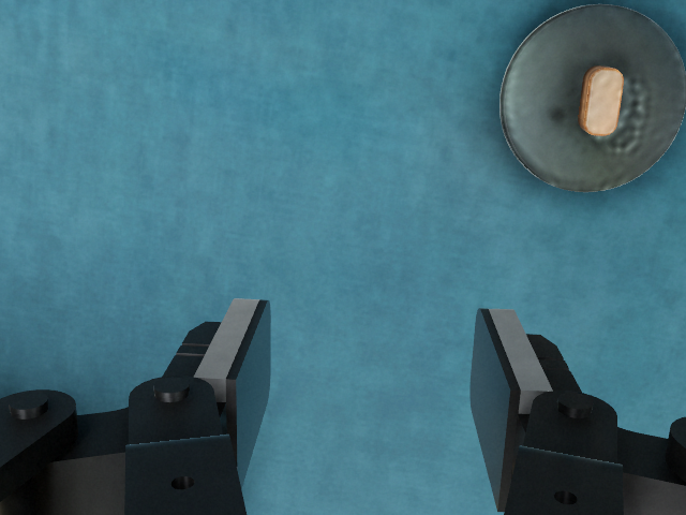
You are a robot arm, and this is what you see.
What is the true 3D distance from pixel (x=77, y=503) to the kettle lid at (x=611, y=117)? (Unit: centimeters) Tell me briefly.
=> The kettle lid at (x=611, y=117) lies at a distance from pixel (x=77, y=503) of about 20.8 cm.
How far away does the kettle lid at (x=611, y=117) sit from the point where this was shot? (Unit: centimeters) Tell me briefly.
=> The depth of the kettle lid at (x=611, y=117) is 25.9 cm.
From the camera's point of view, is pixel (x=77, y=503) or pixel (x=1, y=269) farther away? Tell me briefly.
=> Between pixel (x=1, y=269) and pixel (x=77, y=503), the one lying at greater depth is pixel (x=1, y=269).
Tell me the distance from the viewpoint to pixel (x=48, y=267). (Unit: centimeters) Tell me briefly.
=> Pixel (x=48, y=267) appears at a camera distance of 30.9 cm.
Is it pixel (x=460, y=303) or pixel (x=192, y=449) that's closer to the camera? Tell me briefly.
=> Checking pixel (x=460, y=303) against pixel (x=192, y=449), the one with less depth is pixel (x=192, y=449).
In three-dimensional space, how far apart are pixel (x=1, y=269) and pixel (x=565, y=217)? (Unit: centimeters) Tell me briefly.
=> As the crow flies, pixel (x=1, y=269) to pixel (x=565, y=217) is 21.3 cm.
